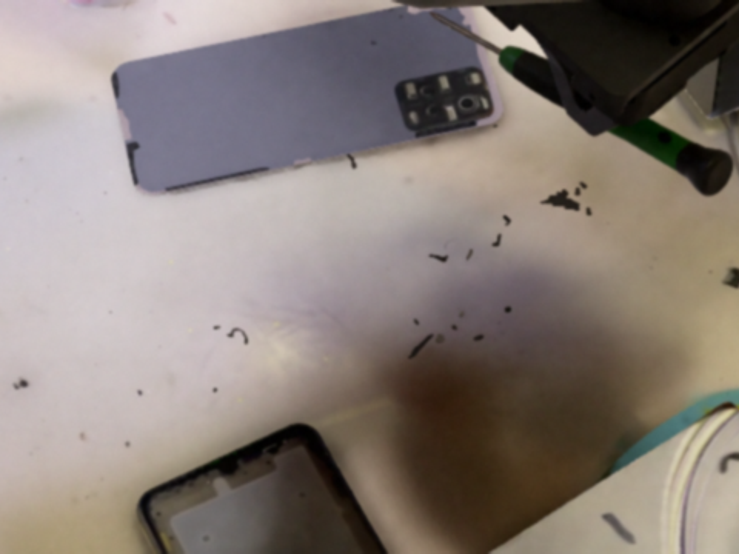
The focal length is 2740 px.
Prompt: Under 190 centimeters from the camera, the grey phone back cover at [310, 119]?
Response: yes

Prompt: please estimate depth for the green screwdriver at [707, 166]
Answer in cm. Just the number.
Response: 95.2

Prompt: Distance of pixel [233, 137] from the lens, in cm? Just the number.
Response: 116.2

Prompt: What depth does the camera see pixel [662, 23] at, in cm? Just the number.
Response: 89.0

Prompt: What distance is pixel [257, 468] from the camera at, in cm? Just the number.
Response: 106.5

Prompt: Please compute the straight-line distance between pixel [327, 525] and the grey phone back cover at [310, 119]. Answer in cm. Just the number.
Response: 19.9

